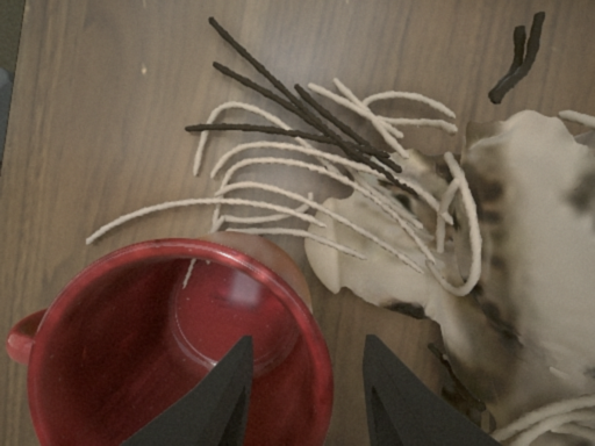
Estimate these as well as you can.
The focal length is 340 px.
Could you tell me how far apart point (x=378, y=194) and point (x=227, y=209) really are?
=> 76 millimetres.
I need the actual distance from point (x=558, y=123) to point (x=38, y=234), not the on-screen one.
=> 225 millimetres.
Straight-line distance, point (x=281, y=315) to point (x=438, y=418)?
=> 117 millimetres.
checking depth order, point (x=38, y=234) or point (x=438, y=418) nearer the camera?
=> Point (x=438, y=418).
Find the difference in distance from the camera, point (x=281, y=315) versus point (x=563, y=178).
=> 81 millimetres.
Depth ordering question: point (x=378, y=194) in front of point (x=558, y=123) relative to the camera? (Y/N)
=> N.
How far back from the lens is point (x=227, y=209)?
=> 176 millimetres.
